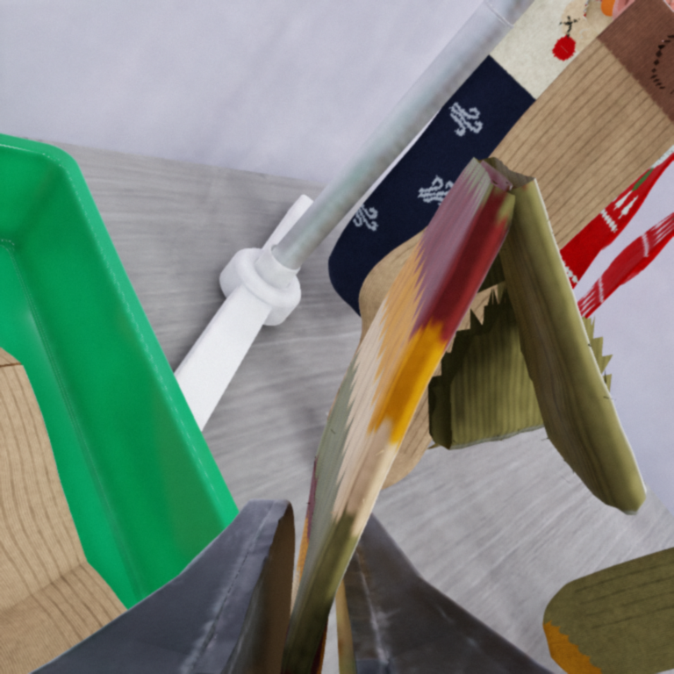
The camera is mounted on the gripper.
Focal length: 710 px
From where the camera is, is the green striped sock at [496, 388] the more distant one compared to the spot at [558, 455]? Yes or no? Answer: no
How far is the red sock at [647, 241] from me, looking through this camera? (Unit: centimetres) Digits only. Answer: 61.5
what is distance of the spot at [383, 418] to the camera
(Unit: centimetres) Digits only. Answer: 6.9
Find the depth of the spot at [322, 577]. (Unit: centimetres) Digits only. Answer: 7.5
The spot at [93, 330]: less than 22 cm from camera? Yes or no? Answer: no
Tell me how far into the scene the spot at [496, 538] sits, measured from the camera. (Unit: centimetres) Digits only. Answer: 54.4
